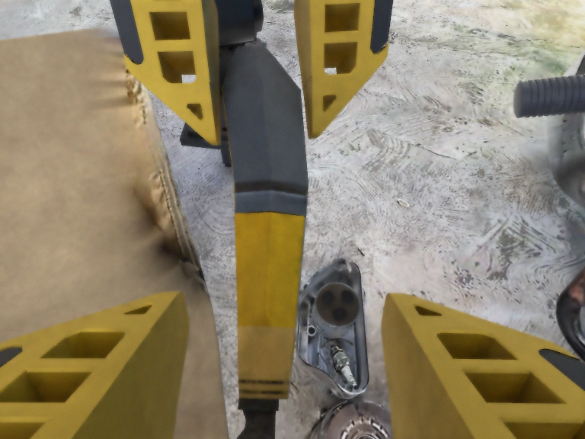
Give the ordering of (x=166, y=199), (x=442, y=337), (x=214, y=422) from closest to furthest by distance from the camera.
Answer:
(x=442, y=337)
(x=214, y=422)
(x=166, y=199)

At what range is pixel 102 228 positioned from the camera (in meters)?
0.281

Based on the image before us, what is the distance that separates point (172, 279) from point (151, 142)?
0.114 m

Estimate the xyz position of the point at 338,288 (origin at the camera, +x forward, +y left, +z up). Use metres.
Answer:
(0.465, -0.058, -0.087)

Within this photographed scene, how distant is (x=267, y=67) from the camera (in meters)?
0.146

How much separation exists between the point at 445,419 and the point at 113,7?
0.129m

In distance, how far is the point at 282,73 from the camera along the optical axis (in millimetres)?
145

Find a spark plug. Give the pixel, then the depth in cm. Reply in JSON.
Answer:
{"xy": [340, 364], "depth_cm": 45.6}

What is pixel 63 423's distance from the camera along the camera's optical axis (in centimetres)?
4.7

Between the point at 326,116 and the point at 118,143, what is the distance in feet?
0.747

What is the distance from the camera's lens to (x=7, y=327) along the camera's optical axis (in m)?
0.244

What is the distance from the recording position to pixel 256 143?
0.128 m

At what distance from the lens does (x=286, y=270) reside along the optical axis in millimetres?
112

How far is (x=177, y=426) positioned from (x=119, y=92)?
24.8cm

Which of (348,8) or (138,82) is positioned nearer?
(348,8)

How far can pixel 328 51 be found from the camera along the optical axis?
0.127 meters

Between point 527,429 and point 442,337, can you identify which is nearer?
point 527,429

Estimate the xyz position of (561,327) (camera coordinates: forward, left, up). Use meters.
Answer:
(0.244, -0.178, -0.071)
